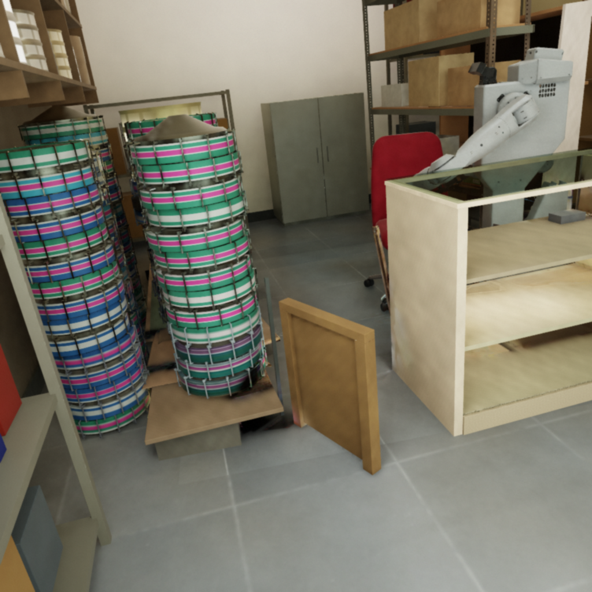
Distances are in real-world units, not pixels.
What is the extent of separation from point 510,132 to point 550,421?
1222 millimetres

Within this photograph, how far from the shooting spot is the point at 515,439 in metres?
1.779

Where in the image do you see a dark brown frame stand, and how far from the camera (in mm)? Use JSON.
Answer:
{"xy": [374, 229], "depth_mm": 2352}

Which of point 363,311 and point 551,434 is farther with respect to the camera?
point 363,311

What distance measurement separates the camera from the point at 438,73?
318.8 centimetres

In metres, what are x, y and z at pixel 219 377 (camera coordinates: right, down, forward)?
(-0.299, 0.319, 1.971)

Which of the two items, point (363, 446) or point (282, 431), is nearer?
point (363, 446)

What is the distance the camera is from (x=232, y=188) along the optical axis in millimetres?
1769

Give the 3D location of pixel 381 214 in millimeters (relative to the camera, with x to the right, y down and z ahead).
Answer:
(528, -503, 3105)

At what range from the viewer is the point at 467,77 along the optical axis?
2.944 m

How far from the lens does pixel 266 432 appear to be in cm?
196.0

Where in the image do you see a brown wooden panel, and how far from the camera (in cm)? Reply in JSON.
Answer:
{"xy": [322, 377], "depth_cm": 176.0}

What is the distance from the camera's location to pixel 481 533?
4.694ft

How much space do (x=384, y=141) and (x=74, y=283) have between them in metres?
2.031

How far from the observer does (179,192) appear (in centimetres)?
167.1

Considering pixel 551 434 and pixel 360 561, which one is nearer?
pixel 360 561

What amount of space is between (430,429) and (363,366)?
0.532 m

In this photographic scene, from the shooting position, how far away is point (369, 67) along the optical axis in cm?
403.5

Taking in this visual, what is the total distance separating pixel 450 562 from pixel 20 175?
176.8 cm
